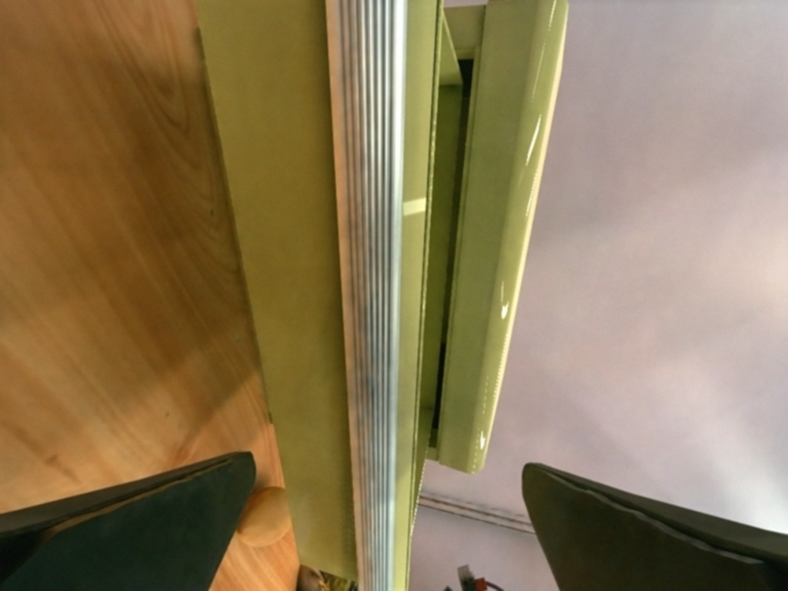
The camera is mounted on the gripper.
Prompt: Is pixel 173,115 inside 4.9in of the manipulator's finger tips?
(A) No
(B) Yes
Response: A

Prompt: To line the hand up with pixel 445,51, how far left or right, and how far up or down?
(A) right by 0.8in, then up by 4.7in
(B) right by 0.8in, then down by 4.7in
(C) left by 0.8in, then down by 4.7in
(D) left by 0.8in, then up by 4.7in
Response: A

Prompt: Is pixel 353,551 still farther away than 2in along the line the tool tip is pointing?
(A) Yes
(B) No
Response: B

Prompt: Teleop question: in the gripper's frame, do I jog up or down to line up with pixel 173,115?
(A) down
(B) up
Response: B

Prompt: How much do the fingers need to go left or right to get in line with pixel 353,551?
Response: Left by 0.7in

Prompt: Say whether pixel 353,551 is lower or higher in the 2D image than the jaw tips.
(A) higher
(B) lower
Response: B

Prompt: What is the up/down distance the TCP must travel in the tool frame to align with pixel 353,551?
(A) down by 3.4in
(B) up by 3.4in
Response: A

